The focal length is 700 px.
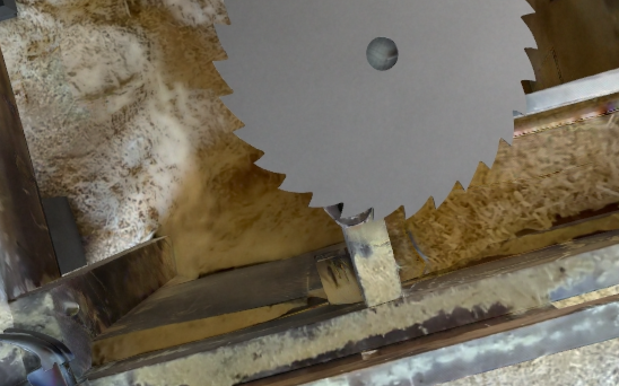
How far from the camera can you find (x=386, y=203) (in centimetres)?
64.9

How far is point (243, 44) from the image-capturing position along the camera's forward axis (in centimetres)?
60.5

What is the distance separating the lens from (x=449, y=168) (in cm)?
65.9

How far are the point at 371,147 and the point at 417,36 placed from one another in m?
0.109

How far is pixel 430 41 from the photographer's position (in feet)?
2.106

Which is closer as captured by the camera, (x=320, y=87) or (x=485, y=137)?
(x=320, y=87)

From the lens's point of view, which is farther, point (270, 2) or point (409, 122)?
point (409, 122)

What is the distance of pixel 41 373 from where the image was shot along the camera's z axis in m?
0.661

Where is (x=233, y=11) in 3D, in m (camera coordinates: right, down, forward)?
(-0.066, -0.156, 0.600)

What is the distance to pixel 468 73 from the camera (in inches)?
25.71

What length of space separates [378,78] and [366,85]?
0.013 meters

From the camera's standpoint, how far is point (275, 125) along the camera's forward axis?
0.618 metres

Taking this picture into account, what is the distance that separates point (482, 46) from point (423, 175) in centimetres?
13.2

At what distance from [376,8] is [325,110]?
10.2 cm

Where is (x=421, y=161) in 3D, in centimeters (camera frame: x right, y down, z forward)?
(10.5, -2.9, 65.2)

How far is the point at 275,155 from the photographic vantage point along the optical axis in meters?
0.621
